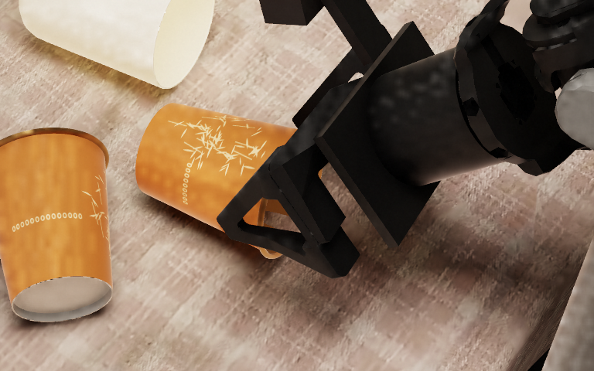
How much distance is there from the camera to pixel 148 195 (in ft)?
2.309

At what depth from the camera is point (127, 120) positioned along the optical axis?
735 mm

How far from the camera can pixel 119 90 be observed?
0.749m

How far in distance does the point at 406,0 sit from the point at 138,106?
19.3 cm

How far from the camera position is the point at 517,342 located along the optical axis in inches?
25.55

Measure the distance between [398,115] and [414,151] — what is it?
1.8cm

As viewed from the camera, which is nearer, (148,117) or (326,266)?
(326,266)

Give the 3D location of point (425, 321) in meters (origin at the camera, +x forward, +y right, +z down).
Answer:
(0.653, 0.070, 0.074)

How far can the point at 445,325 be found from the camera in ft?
2.139

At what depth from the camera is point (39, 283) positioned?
60.8 cm

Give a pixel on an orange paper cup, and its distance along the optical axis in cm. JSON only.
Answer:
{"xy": [74, 222], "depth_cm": 62.4}

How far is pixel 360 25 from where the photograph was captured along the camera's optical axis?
550mm

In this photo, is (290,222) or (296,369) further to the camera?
(290,222)

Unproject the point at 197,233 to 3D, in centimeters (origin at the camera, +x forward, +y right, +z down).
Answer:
(68.6, -5.7, 2.8)

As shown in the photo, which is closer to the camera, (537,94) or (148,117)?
(537,94)

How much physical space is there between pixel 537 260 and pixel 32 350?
28.2 cm

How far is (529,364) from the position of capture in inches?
30.24

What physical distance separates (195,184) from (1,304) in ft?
0.417
